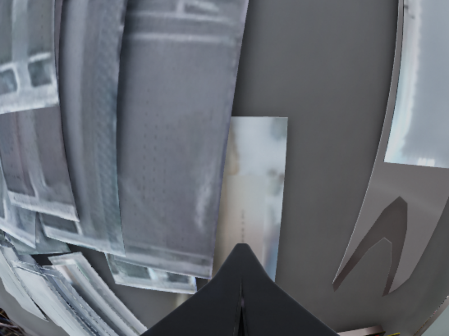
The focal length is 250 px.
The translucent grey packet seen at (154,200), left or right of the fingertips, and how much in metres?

Left 0.034 m

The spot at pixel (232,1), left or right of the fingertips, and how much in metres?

Left 0.003 m

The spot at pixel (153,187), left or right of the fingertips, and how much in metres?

Left 0.034 m

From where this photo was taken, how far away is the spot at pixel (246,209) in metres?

About 0.100 m

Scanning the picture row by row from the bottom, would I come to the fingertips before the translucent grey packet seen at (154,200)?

Yes

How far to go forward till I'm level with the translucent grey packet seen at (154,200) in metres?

About 0.007 m

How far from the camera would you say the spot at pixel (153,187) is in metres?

About 0.092 m

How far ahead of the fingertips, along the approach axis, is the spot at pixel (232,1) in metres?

About 0.010 m

